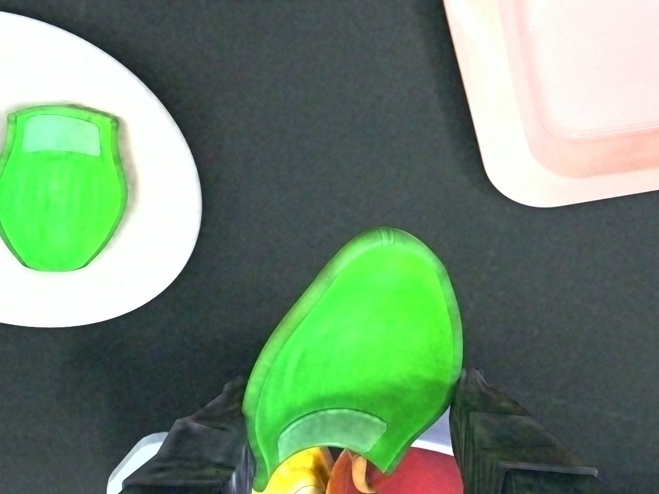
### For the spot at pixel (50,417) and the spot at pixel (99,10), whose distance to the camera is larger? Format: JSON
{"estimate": "spot at pixel (50,417)"}

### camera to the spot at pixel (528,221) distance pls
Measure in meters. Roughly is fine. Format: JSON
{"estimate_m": 0.23}

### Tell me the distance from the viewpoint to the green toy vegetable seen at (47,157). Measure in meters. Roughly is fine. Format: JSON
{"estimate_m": 0.20}

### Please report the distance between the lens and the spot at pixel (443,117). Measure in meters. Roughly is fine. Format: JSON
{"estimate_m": 0.21}

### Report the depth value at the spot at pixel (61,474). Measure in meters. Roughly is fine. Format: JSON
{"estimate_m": 0.30}

